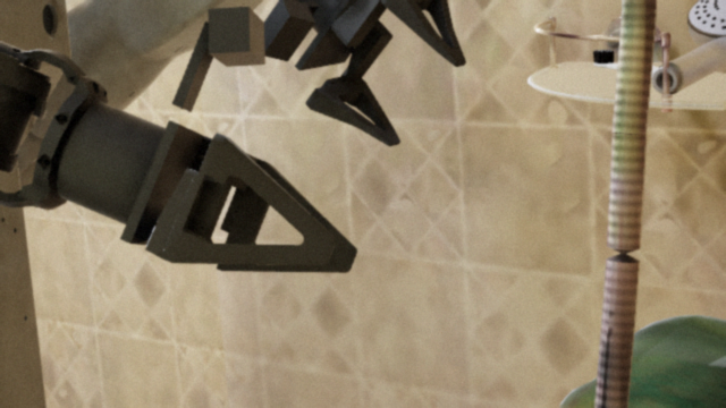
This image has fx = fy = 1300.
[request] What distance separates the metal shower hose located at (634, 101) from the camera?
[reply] about 50 centimeters
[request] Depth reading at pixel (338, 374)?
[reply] about 151 centimeters
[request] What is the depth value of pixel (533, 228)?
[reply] about 131 centimeters
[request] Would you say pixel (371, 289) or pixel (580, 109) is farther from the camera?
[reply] pixel (371, 289)
